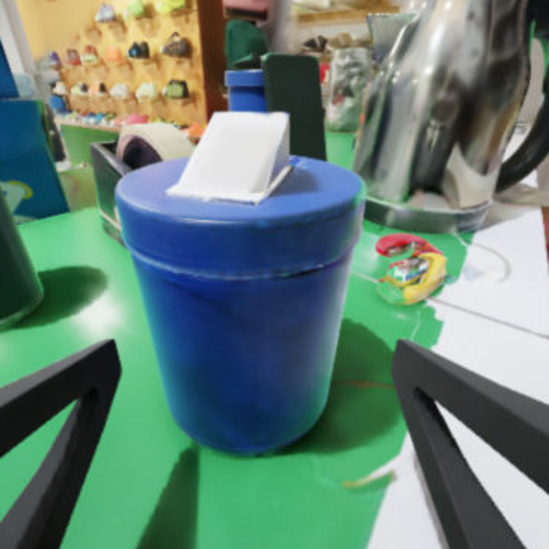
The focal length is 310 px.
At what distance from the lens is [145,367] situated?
0.170m

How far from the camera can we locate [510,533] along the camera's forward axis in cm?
7.4

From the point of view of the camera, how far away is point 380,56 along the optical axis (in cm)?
30.1

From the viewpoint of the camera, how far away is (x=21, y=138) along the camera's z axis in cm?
29.3

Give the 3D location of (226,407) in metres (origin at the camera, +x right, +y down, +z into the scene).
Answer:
(-0.017, 0.048, 0.114)

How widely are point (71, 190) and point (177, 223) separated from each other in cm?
44.9

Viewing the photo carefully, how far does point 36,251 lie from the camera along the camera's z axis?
0.902 feet

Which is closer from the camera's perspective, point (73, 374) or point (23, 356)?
point (73, 374)

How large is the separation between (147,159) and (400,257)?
22.6 centimetres

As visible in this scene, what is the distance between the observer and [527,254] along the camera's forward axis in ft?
0.969

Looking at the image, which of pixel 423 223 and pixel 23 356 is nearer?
pixel 23 356

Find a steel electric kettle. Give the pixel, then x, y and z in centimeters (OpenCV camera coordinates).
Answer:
(457,39), at (14.9, -19.2, 25.2)

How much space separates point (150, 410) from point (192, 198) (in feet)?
0.363

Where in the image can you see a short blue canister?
(254, 355)

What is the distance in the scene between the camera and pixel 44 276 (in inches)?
9.46

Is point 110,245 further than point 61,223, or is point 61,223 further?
point 61,223

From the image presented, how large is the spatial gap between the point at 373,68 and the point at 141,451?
0.368 metres

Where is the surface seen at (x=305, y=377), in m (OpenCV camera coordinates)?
(0.011, 0.037, 0.117)

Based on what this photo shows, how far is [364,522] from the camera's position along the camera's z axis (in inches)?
4.59
